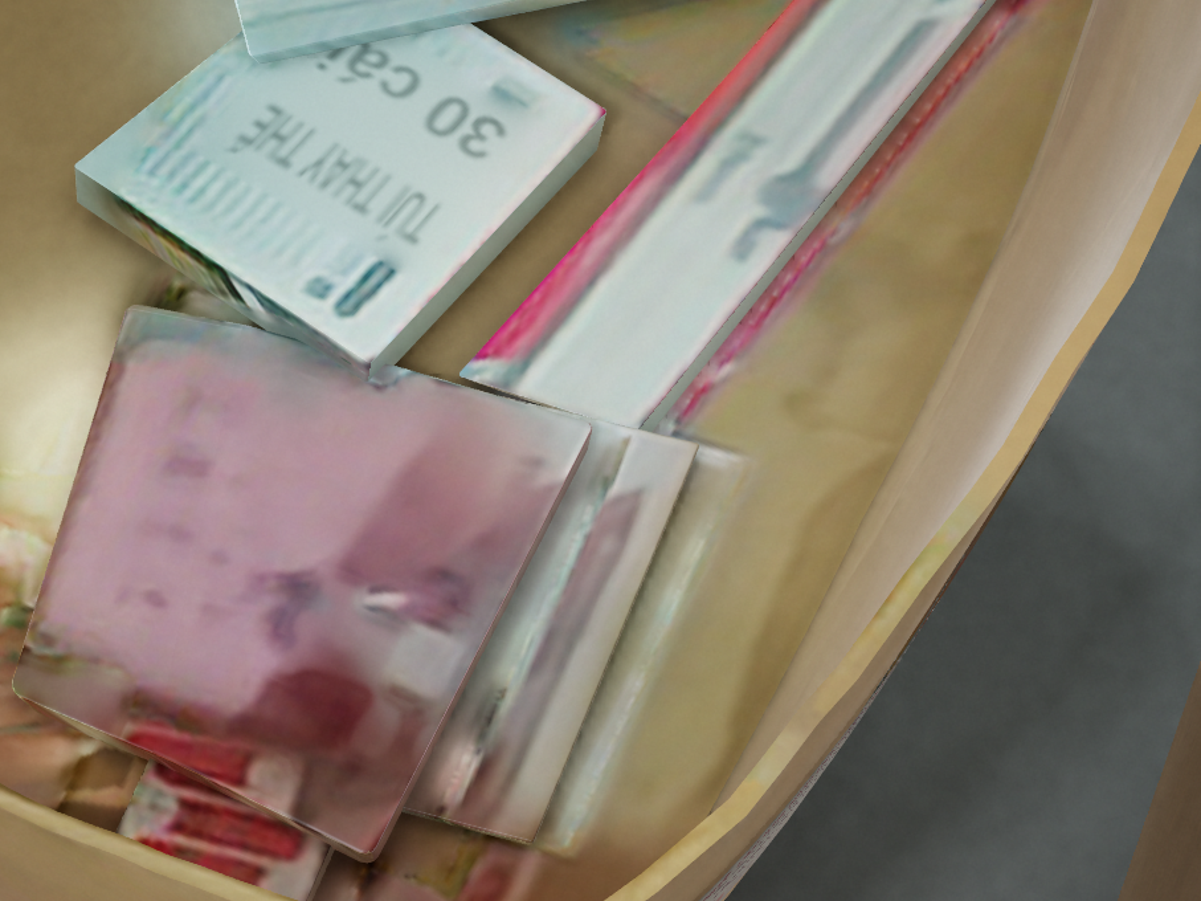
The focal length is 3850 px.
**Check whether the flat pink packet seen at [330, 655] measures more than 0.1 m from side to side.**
yep

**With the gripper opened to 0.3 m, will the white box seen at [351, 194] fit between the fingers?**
yep

